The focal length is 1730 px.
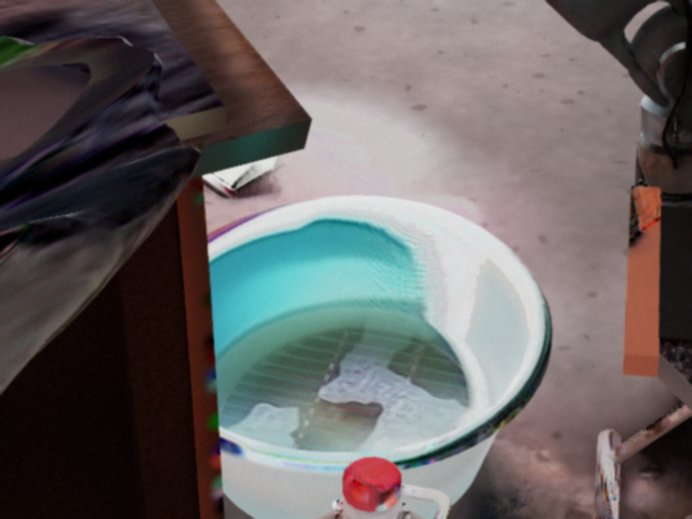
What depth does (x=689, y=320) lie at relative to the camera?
56.98 inches

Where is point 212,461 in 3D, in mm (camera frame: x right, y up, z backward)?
(-93, -141, -1210)

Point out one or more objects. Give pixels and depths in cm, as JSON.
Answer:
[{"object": "small stand", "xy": [670, 262], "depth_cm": 151.2}, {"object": "cabinet", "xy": [197, 228], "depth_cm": 110.4}]

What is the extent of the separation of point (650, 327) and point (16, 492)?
0.554 m

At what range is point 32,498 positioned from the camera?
1191 mm

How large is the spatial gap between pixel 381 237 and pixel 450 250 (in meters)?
0.079

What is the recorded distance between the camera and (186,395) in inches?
46.22

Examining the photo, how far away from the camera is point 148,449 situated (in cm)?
118.5

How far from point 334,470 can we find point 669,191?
17.45 inches

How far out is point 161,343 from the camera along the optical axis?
114.3 centimetres

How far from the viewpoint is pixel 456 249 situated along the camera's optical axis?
5.942 feet

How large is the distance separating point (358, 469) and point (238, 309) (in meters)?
0.577

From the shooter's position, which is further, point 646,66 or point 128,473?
point 646,66

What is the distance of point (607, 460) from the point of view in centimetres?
174.1

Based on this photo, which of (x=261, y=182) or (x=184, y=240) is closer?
(x=184, y=240)

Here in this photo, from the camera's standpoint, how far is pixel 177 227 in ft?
3.615

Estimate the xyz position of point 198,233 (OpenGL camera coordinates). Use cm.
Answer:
(-9.4, 1.7, -110.6)

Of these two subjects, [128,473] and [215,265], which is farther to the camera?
[215,265]
